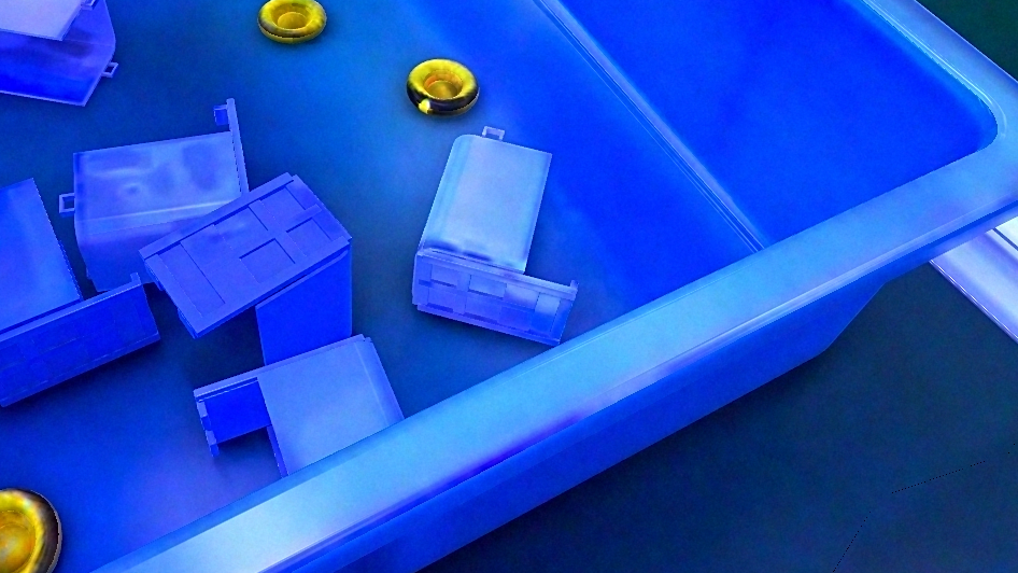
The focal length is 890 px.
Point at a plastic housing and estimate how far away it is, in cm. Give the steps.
Pixel: (259, 228)
Edges: (184, 325), (351, 237)
Apparent span = √((351 − 184)² + (325 − 237)²) = 189 px
Real span ≈ 3.9 cm
Depth = focal length × real span / apparent span = 890 × 3.9 / 189 = 18.4 cm
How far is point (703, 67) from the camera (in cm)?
24.4
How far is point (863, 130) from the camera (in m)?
0.201
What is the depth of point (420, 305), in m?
0.222
